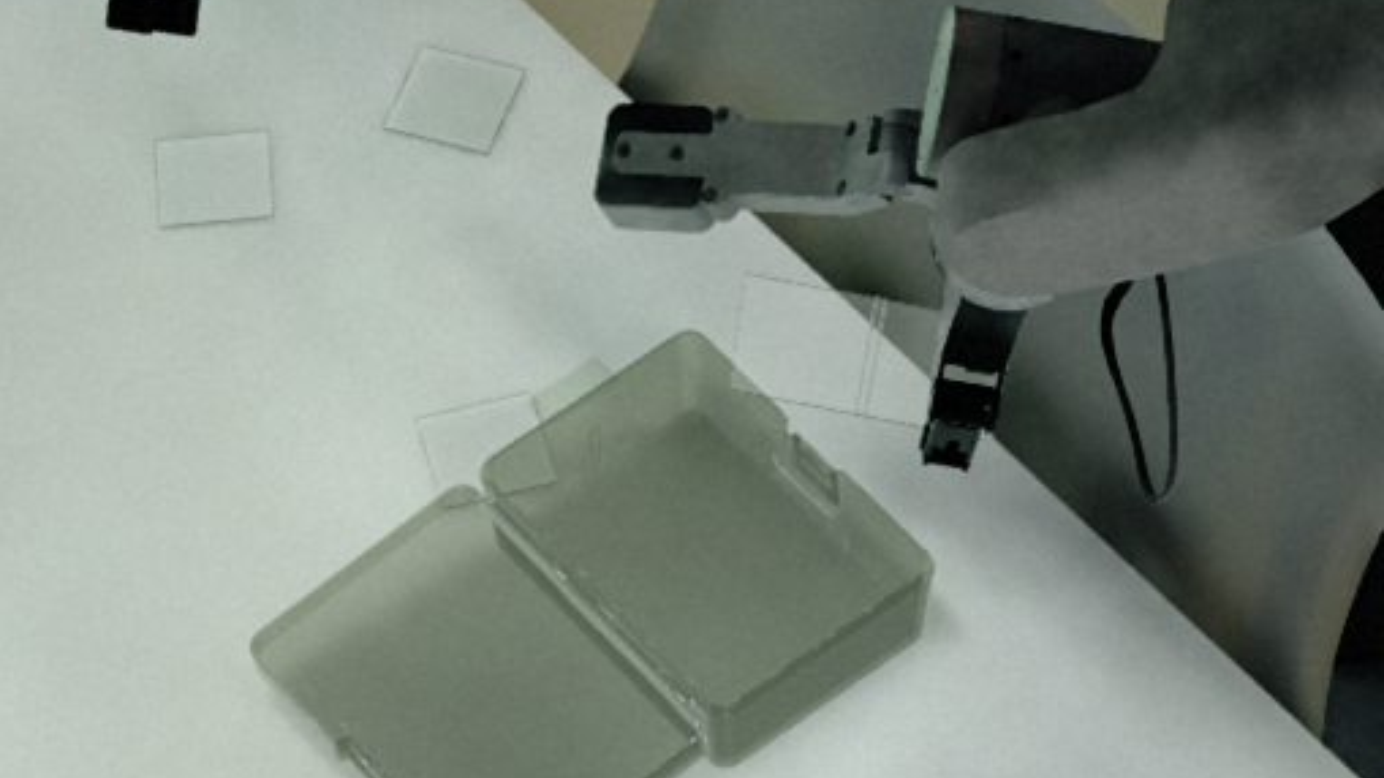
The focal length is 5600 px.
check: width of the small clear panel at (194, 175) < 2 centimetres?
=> No.
